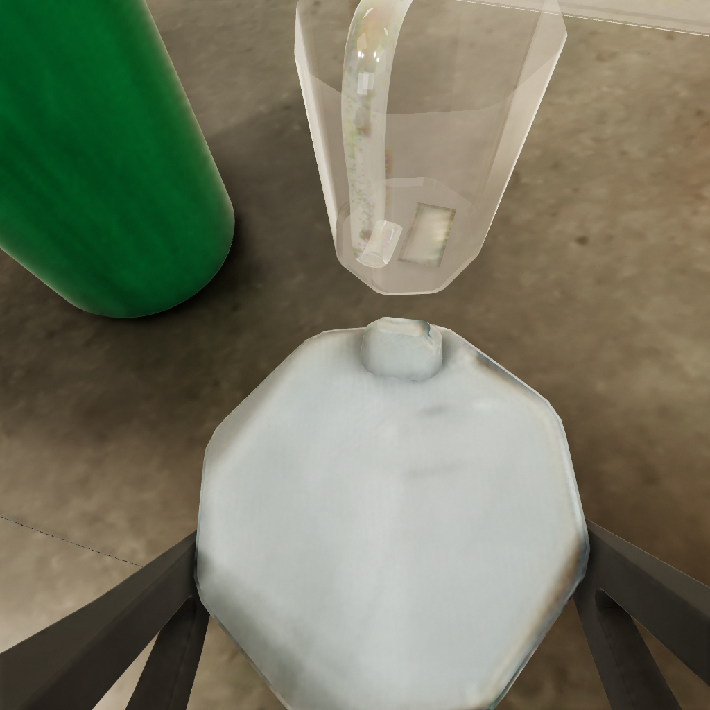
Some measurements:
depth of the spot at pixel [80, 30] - 12.0 centimeters
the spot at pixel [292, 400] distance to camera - 10.9 centimeters
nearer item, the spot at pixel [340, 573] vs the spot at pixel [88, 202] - the spot at pixel [340, 573]
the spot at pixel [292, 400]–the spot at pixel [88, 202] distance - 10.4 centimeters
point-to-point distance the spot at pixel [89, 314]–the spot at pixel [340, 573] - 19.0 centimeters
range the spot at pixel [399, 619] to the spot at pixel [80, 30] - 16.1 centimeters
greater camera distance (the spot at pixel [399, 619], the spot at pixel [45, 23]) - the spot at pixel [45, 23]
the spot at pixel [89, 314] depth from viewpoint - 22.1 centimeters
